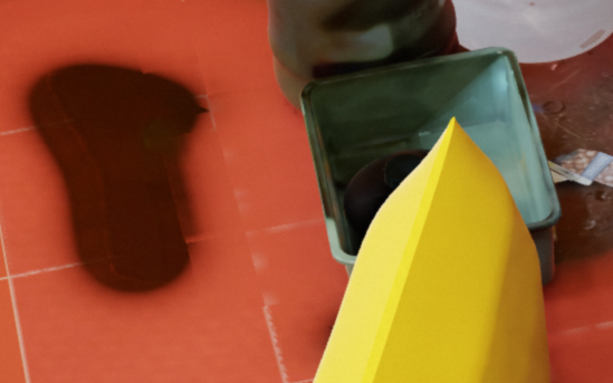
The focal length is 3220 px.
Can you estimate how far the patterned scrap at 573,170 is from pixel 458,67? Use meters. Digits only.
0.20

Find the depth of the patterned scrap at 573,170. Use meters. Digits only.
4.10

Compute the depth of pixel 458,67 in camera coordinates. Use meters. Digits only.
4.14

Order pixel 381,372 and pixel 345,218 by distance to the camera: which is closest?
pixel 381,372

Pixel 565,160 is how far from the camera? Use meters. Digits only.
4.11

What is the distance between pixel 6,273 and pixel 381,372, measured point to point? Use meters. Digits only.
0.93

